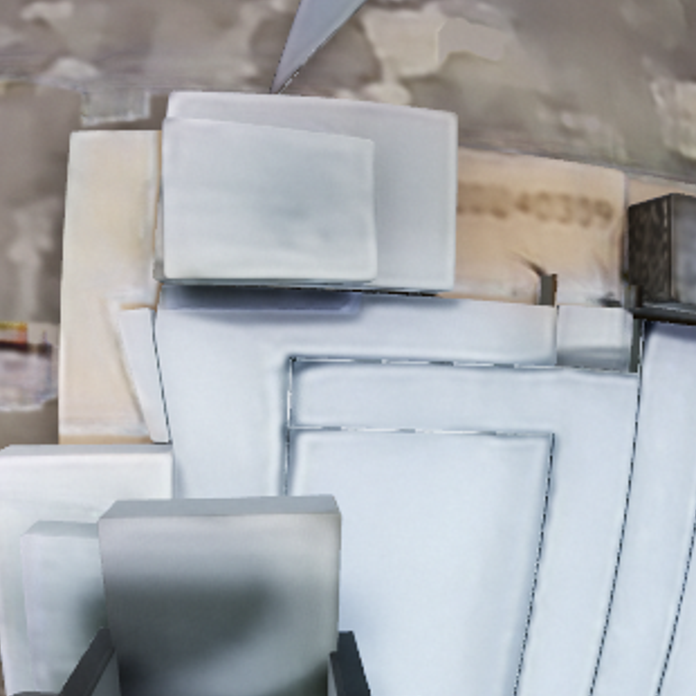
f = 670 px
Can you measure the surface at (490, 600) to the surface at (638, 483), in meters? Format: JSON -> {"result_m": 0.061}
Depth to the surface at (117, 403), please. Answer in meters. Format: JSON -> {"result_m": 0.193}
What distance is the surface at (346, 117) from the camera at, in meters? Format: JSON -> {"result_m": 0.181}
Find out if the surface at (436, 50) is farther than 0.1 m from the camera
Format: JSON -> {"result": true}
